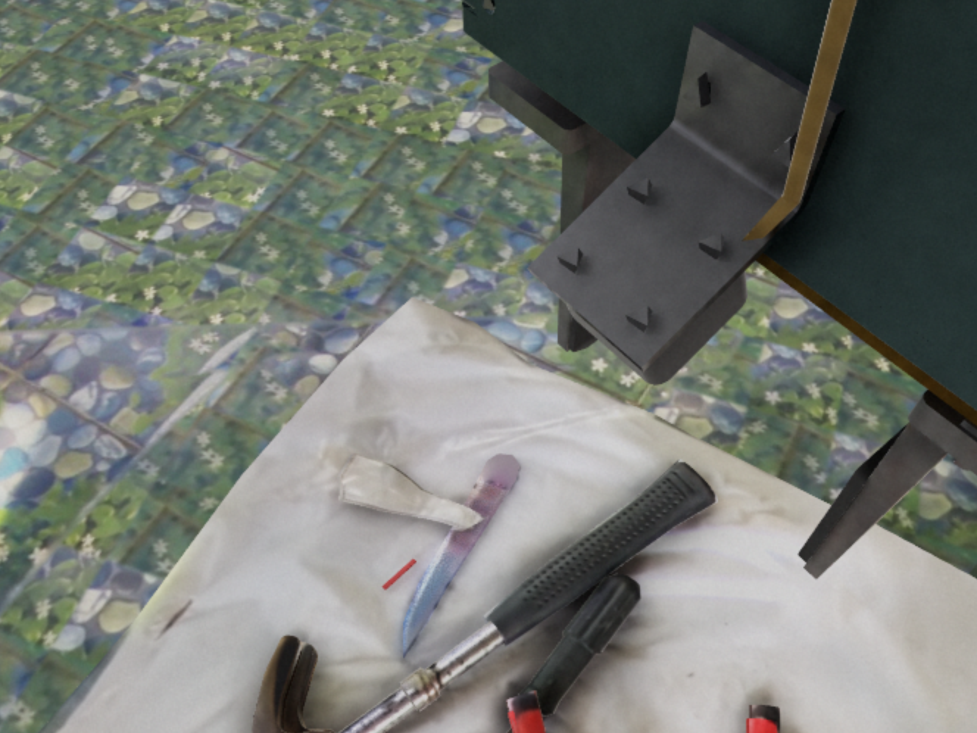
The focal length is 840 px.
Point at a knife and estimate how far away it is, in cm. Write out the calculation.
Location: (456, 542)
Edges: (403, 644), (510, 454)
Apparent size = √((510 - 403)² + (644 - 454)²) = 218 px
Actual size ≈ 11.6 cm
Depth = focal length · actual size / apparent size = 840 · 11.6 / 218 = 44.7 cm
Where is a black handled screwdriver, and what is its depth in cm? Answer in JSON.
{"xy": [551, 691], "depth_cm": 38.4}
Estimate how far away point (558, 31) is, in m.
0.152
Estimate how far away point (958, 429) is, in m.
0.134
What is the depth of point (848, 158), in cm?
11.9
